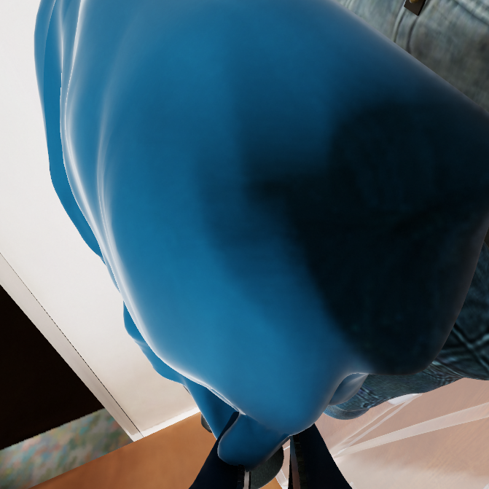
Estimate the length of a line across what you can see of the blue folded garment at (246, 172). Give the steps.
True span ≈ 5.6 cm
Endpoints: (101, 258), (427, 67)
Span in the image = sqrt((427 - 101)^2 + (258 - 67)^2) = 378 px
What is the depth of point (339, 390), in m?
0.086
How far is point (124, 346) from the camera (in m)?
0.646
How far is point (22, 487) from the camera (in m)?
0.870
